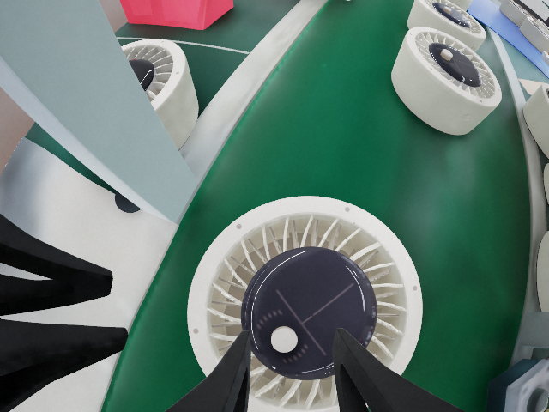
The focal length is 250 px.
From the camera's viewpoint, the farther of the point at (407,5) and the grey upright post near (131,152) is the point at (407,5).
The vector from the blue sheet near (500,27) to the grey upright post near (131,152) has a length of 95.9cm.
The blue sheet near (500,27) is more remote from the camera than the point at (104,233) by 20.2cm.
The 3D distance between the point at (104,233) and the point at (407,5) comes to 67.5cm.
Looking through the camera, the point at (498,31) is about 39.1cm away.
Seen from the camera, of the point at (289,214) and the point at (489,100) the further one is the point at (489,100).
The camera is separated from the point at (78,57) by 6.6cm.
